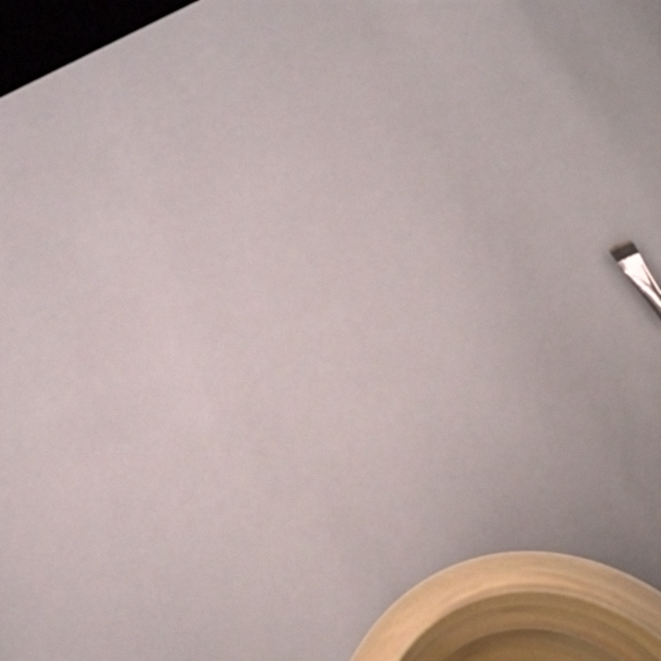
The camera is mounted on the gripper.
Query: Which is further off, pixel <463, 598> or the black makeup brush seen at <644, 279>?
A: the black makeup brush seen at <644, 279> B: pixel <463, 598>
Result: A
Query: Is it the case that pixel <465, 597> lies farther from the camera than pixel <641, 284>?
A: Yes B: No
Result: B
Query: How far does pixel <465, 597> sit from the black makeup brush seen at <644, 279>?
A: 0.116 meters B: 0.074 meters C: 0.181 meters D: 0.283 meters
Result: C
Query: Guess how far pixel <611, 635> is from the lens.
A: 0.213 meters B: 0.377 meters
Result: A
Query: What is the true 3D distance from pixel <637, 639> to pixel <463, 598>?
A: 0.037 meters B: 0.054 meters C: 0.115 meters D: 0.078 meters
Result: B
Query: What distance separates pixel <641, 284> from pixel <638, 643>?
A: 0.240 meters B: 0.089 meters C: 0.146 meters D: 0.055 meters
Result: C
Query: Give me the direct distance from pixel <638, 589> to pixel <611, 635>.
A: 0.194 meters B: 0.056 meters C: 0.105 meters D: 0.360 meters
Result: B
